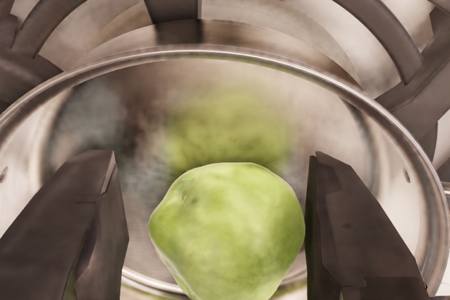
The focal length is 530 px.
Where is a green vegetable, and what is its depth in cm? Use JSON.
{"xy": [222, 207], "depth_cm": 10.4}
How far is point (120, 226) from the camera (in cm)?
11.5
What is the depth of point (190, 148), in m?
0.127
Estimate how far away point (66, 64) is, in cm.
13.7
